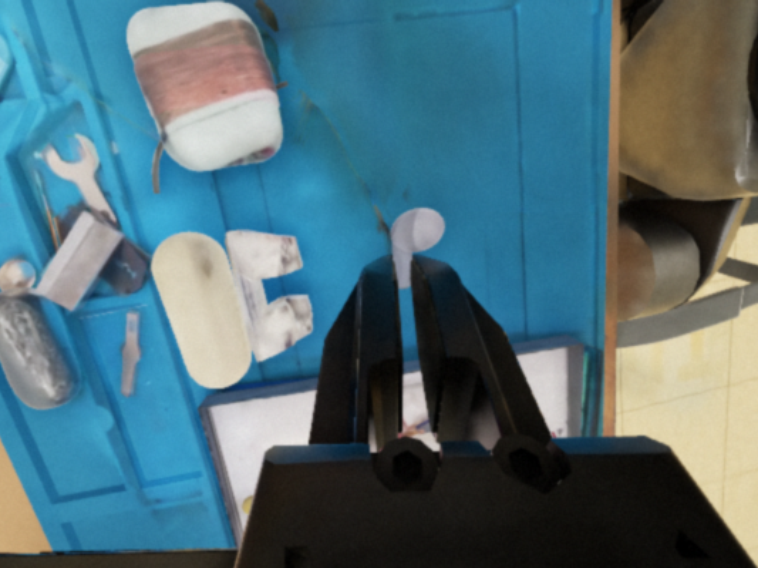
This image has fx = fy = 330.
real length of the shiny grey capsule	0.051 m.
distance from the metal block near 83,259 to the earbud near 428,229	0.138 m.
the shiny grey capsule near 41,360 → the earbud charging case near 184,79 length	0.124 m.
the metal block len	0.039 m.
